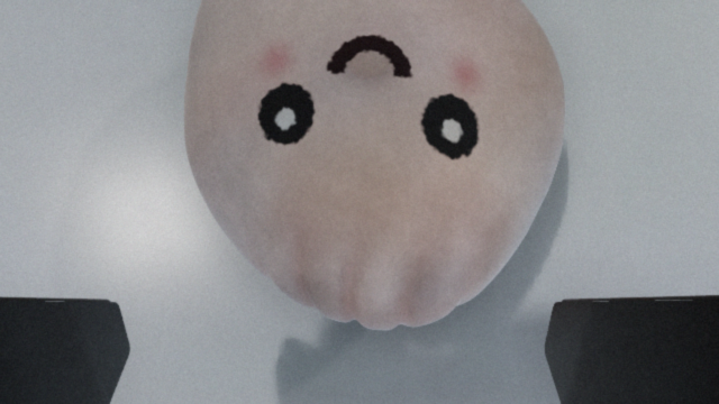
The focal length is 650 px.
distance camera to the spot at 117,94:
19 cm
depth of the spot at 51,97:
19 cm
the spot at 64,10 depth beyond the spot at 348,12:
7 cm
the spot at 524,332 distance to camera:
18 cm
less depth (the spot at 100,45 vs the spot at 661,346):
The spot at 661,346
